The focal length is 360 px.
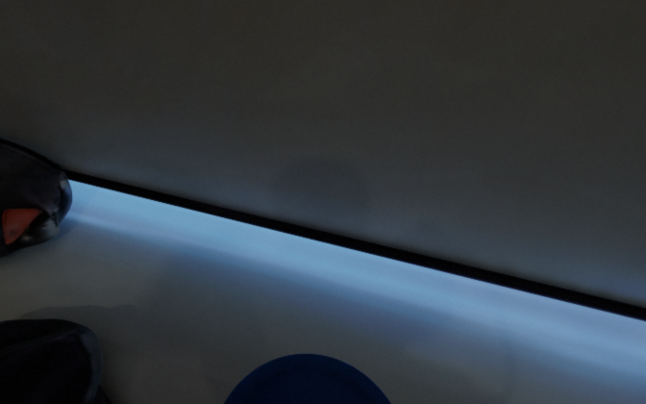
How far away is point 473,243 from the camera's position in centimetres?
41.0

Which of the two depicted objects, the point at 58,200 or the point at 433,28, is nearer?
the point at 433,28

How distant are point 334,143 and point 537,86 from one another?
171 mm

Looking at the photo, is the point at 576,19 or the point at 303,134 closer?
the point at 576,19

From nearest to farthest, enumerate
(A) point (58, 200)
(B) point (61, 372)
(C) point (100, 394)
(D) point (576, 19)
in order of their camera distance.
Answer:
(D) point (576, 19)
(B) point (61, 372)
(C) point (100, 394)
(A) point (58, 200)

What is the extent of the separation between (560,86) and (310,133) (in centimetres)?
20.5

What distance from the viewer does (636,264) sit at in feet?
1.216

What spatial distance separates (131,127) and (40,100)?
0.135 meters

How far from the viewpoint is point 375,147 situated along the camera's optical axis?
1.177 ft

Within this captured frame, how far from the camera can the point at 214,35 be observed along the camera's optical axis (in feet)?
1.066

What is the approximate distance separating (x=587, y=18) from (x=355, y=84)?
0.517 feet

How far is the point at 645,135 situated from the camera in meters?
0.291

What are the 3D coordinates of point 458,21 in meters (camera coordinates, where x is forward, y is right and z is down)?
(0.271, 0.093, -0.125)

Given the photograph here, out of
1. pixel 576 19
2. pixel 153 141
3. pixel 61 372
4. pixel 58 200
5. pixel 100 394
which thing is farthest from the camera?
pixel 58 200

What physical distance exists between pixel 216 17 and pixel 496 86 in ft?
0.774

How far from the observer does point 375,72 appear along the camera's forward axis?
0.310 metres

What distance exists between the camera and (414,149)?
0.350 metres

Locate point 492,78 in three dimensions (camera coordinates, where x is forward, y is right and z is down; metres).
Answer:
(0.291, 0.127, -0.092)

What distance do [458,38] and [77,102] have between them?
1.398 ft

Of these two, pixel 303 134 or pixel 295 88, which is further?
pixel 303 134

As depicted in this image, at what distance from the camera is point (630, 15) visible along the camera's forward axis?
0.810 ft

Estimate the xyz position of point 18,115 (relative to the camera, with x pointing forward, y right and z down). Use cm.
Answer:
(47.3, -42.5, -11.9)

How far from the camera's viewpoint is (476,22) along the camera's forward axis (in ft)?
0.883
